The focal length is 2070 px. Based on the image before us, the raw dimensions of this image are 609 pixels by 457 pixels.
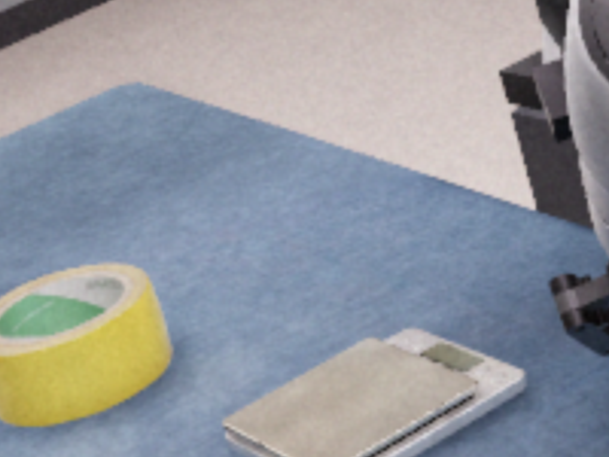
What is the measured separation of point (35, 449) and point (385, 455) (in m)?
0.236

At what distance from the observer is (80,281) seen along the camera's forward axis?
122.6 centimetres

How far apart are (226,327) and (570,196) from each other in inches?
11.70

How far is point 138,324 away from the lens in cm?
116.4

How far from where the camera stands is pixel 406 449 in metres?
1.002

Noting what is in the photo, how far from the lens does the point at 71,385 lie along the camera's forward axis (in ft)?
3.778

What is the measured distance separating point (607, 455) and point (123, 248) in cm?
50.4

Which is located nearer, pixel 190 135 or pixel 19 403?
pixel 19 403

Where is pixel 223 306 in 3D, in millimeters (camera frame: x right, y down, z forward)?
(-48, 47, 1245)

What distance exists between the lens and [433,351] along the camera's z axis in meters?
1.084

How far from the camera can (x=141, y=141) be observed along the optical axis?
157.3 cm

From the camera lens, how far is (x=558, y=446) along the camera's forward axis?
98.0cm

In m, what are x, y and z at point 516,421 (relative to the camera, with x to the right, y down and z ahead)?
(0.104, 0.095, 1.013)

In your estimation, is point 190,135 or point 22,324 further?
point 190,135

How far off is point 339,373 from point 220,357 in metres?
0.123

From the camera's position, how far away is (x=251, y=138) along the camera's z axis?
1507mm

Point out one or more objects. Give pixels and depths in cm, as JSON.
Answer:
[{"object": "yellow tape roll", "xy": [102, 330], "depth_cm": 114.8}, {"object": "digital scale", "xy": [382, 382], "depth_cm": 105.2}]
